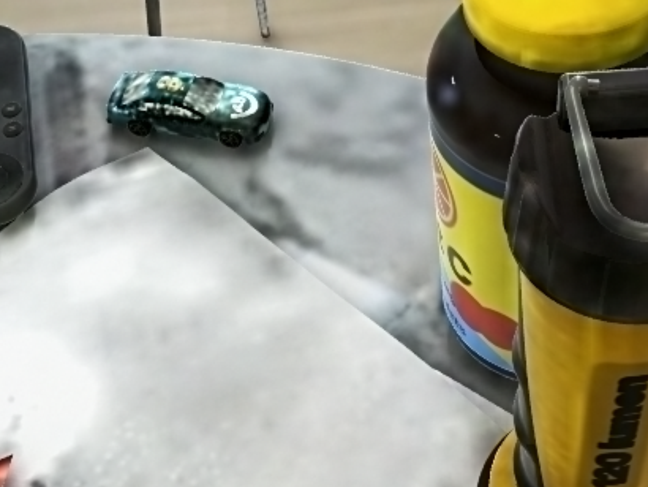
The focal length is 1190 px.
Prompt: The toy car width (centimetres)? Reply in plain English.
Response: About 2.7 cm.

Prompt: Would you say the white paper @ (x=179, y=453) or the toy car is farther from the camera? Reply in plain English.
Response: The toy car is farther.

Prompt: Next: overall length of the toy car. (Unit: centimetres) Reply in plain English.
Response: Probably 7.2 cm.

Prompt: Tell me the distance from the viewpoint to the black remote control. (Unit: centimetres) Reply in plain English.
Response: Around 48.2 cm.

